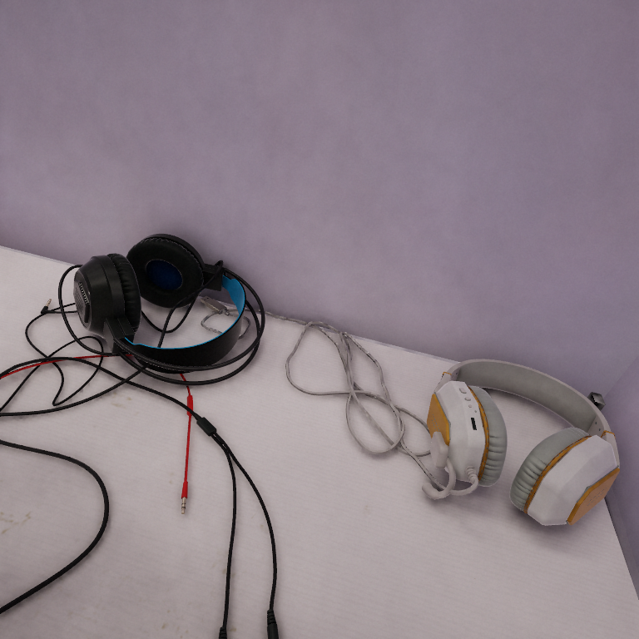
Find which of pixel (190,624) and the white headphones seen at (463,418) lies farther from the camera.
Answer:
The white headphones seen at (463,418).
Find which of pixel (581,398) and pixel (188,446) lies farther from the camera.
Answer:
Pixel (581,398).
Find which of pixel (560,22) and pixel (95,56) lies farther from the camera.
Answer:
Pixel (95,56).
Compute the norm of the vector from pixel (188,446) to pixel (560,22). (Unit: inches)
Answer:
Approximately 20 inches.
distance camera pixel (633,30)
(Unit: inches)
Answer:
Approximately 14 inches.
